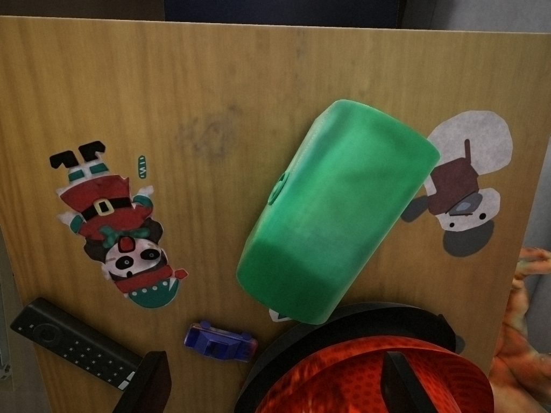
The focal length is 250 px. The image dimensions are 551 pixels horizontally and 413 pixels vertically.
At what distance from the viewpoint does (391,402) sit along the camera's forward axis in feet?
0.301

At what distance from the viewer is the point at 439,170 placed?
0.765 ft

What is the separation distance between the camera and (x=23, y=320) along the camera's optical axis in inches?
8.76

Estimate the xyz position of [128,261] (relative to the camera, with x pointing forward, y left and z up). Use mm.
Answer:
(233, 138, -51)

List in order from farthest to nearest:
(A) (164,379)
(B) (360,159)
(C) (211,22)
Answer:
(C) (211,22) → (B) (360,159) → (A) (164,379)

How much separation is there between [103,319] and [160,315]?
0.054 m

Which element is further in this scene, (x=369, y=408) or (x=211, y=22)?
(x=211, y=22)

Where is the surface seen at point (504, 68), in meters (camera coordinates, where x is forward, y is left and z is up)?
(0.215, -0.199, 0.120)

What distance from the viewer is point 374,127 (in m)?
0.136

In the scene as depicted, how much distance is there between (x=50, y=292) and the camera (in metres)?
0.235

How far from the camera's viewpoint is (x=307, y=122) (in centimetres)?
21.4

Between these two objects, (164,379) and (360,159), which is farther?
(360,159)

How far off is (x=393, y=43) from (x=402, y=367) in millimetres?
230

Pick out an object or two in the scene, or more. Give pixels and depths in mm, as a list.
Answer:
- green box (380,169): 140 mm
- black remote (106,364): 240 mm
- small blue toy car (231,348): 245 mm

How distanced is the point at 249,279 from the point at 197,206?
3.76 inches

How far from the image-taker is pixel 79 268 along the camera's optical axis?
231mm

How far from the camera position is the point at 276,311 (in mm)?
160

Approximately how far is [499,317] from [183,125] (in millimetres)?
388
